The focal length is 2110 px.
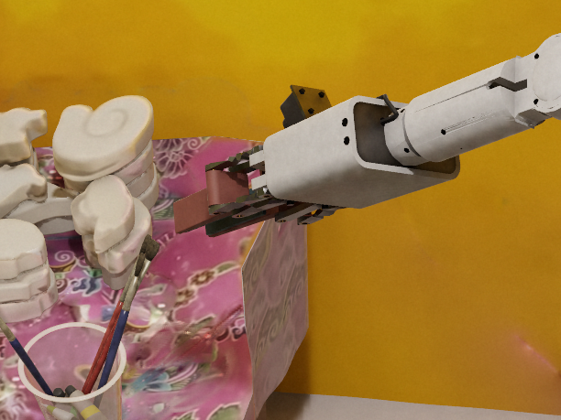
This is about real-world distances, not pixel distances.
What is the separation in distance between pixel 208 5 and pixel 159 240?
0.665ft

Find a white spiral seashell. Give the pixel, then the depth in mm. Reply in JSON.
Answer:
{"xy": [128, 130], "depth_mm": 1599}

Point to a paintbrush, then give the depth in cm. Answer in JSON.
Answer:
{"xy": [25, 360], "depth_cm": 142.3}

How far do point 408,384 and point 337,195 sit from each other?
70.7cm

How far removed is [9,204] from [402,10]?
14.19 inches

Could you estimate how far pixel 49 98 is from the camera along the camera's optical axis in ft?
5.73

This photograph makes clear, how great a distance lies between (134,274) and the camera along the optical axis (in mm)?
1413

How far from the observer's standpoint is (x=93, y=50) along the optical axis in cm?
171.7

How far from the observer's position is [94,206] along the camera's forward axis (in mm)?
1569

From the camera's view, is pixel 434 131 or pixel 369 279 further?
pixel 369 279

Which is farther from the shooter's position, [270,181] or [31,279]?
[31,279]

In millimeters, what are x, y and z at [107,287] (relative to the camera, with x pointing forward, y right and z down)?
(1592, -130, 59)

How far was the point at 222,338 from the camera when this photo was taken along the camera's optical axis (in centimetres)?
154.7

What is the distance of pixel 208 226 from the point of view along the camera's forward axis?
139.0 centimetres

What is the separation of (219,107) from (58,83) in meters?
0.14

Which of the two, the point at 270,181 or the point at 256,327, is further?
the point at 256,327

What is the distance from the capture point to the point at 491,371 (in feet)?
6.34

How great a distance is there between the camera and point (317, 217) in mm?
1345

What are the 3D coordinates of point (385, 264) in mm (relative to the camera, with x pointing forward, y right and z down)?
(1871, 93, 49)
